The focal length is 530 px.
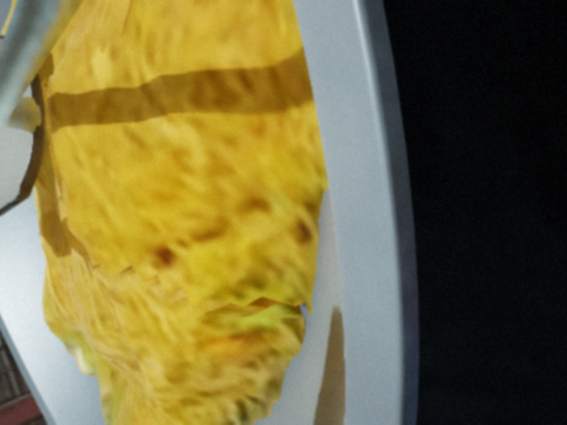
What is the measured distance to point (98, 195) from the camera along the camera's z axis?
17.7 centimetres

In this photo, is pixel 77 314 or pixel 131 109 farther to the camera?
pixel 77 314

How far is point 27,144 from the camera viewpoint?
20.2cm

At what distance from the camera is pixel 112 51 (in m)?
0.169

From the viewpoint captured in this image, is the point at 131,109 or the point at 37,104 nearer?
the point at 131,109

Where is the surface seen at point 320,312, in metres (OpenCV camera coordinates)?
(0.011, 0.030, 0.162)

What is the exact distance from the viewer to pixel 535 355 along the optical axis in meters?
0.159

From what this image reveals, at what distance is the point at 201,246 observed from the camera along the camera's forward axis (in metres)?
0.173

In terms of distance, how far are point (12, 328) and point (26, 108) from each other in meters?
0.211

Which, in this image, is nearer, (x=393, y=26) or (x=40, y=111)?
(x=393, y=26)

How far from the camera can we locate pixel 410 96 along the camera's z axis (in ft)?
0.561

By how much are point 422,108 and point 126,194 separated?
0.320 ft

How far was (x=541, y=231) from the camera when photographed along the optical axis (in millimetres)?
147

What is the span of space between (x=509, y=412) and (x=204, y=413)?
115mm

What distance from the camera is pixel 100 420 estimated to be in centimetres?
30.2

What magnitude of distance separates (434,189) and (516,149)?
0.033 meters

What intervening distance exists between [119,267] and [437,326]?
0.114 meters

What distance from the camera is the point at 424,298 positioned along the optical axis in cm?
19.1

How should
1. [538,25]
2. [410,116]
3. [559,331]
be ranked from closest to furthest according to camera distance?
1. [538,25]
2. [559,331]
3. [410,116]

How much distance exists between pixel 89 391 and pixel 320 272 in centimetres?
21.3

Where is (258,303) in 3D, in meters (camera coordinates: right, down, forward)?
(-0.009, 0.033, 0.191)

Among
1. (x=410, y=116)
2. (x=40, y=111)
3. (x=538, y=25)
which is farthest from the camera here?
(x=40, y=111)

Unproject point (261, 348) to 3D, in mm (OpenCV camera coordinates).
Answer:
(-8, 49, 191)
